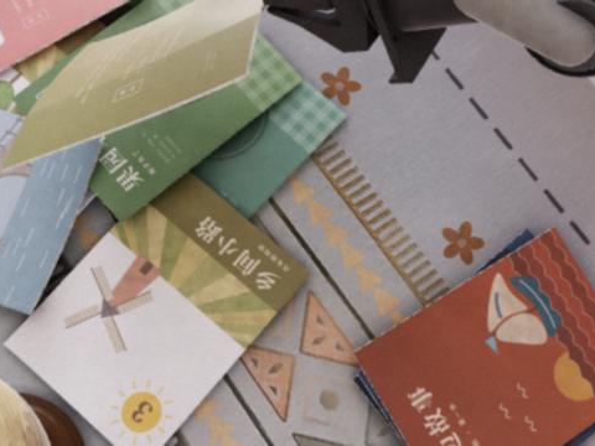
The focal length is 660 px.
What's the z-distance of the teal book @ x=255, y=153 from the camera in mm? Leave out the unit.
Answer: 649
Which is nearer in depth, the olive green book @ x=77, y=103 or the windmill book @ x=144, y=309?
Answer: olive green book
How far away does the blue book @ x=586, y=432 sit from the point where this was shot in mm? Leave out the unit.
Answer: 585
For this image, determine the depth of the red book @ x=434, y=372. Report lengths in mm. Leave out the unit.
Answer: 589
Between point x=441, y=234 and point x=143, y=78, which is at greater depth?
Answer: point x=441, y=234
From where this photo was taken, how far away is point x=376, y=327 in mm? Leave out the unit.
Answer: 616
